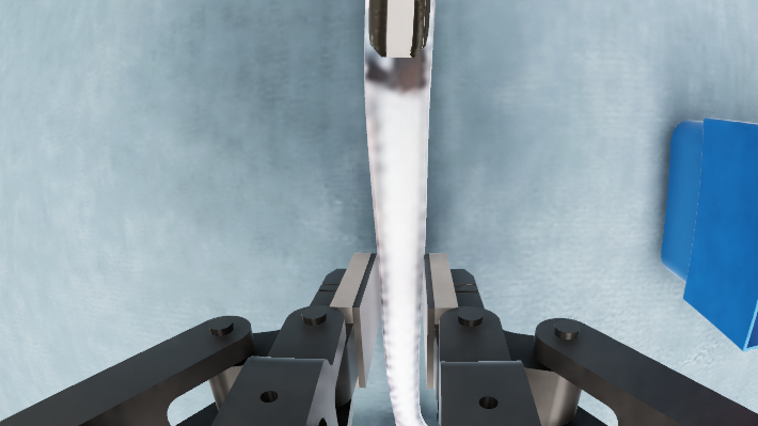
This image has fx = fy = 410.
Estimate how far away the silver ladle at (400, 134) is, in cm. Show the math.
Actual size ≈ 1.6 cm
Edges: (367, 134), (428, 134)
Size in the image = 428 - 367 = 61 px
Depth = focal length * actual size / size in the image = 410 * 1.6 / 61 = 10.8 cm
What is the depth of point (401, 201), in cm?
11.0
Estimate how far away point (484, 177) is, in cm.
13.2
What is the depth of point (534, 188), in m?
0.133
